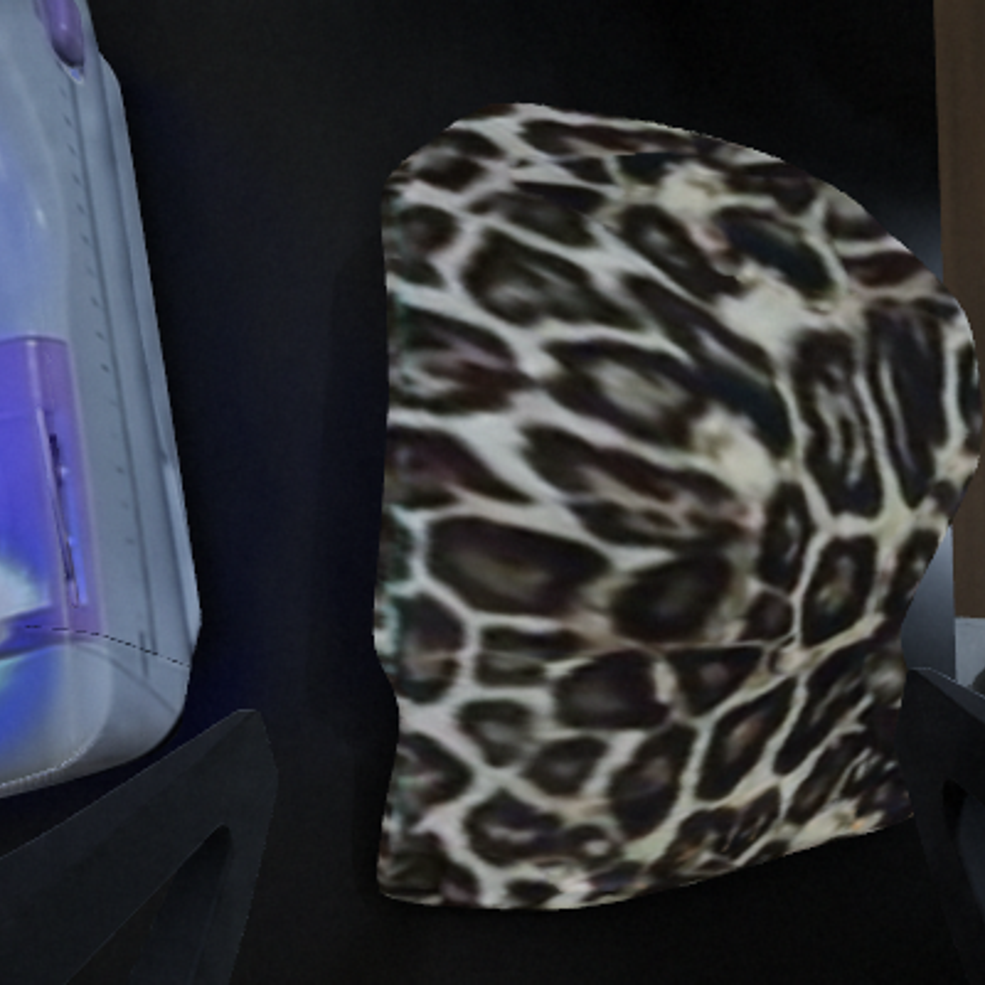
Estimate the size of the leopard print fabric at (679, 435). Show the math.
Physical span ≈ 22.0 cm
Edge pixels: (671, 888), (685, 130)
Span in pixels = sqrt((685 - 671)^2 + (888 - 130)^2) = 758 px
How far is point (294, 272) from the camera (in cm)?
29.0
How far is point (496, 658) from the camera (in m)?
0.21
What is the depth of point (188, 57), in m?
0.31
